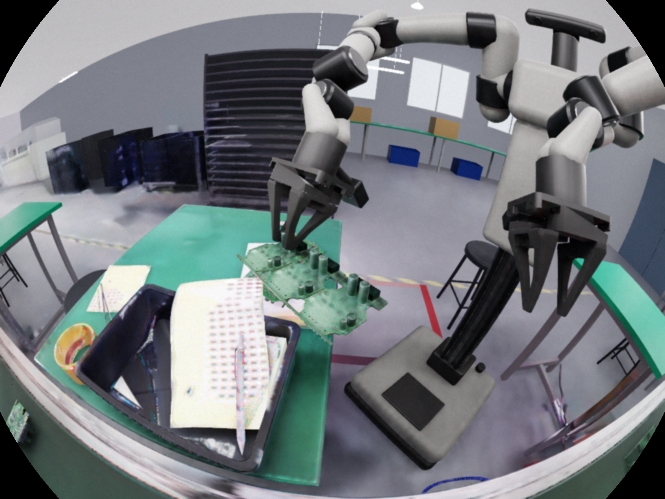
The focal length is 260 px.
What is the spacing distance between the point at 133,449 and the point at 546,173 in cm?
50.3

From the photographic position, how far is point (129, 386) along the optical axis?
0.226 m

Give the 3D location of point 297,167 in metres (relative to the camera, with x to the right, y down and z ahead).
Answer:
(-0.039, -0.093, 0.275)

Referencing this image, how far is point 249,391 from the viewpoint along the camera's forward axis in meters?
0.236

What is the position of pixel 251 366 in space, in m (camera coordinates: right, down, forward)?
(-0.090, 0.131, 0.255)

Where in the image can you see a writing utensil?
(239, 407)

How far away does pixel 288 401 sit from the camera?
0.265 meters

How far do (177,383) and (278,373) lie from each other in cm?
13.0

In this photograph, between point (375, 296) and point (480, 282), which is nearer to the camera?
point (375, 296)

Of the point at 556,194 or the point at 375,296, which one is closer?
the point at 556,194

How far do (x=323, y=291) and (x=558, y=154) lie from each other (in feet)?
0.899

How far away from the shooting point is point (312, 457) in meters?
0.209

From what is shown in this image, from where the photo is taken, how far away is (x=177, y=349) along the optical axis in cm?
25.1

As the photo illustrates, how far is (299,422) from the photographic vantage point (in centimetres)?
24.3

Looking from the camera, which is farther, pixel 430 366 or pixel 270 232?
pixel 430 366

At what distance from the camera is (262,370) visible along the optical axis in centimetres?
25.4

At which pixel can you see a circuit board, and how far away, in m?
[341,307], 0.247 m

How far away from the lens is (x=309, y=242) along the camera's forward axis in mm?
523

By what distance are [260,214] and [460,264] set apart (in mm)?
1175
